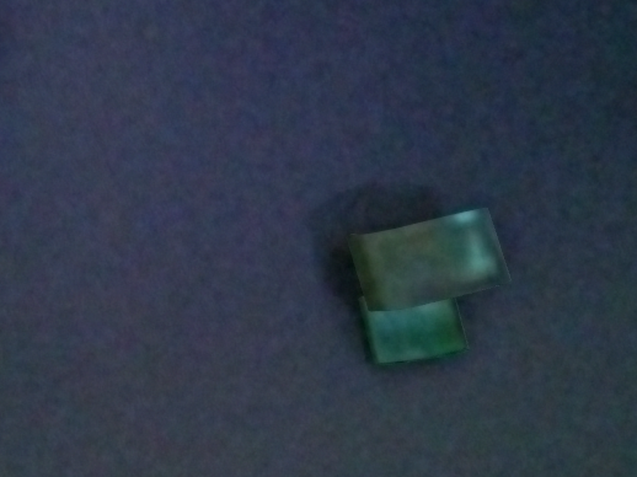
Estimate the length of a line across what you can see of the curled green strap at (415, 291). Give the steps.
Actual size ≈ 4.0 cm
Opposite edges: (359, 303), (509, 273)
Size in the image = √((509 − 359)² + (303 − 273)²) = 153 px
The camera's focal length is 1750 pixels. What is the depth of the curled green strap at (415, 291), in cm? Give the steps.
Distance from the camera = focal length × actual size ÷ size in the image = 1750 × 4.0 ÷ 153 = 45.8 cm
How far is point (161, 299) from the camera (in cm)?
44.8
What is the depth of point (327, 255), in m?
0.469
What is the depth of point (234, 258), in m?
0.459
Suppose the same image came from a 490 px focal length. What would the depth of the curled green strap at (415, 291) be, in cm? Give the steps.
Distance from the camera = focal length × actual size ÷ size in the image = 490 × 4.0 ÷ 153 = 12.8 cm
